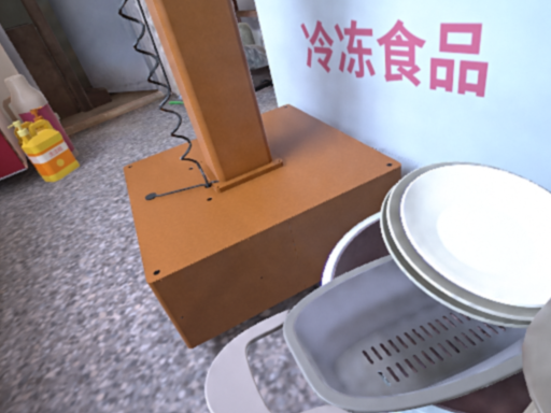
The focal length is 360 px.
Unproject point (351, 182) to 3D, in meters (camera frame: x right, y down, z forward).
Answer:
(0.159, -0.050, 0.748)

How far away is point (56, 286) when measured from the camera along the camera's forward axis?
43.35 inches

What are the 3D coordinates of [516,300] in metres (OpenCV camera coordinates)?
(0.197, 0.077, 0.291)

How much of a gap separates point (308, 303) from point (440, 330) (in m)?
0.144

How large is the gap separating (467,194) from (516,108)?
370 millimetres

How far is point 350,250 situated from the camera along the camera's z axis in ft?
1.603

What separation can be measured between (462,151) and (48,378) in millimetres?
1063

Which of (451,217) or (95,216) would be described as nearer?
(451,217)

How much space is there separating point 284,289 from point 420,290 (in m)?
0.422

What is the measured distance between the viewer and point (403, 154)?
3.042ft

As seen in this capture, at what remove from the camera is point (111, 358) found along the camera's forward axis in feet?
2.755

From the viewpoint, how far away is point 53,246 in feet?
4.225

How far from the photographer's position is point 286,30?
1.068 m

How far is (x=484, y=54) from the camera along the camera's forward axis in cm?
64.2

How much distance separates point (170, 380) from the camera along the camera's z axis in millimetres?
761

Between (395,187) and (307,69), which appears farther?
(307,69)

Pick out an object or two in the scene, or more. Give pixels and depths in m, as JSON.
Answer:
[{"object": "dish", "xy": [532, 250], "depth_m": 0.349}, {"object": "draining basket", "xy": [324, 345], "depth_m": 0.344}]

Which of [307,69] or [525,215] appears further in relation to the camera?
[307,69]
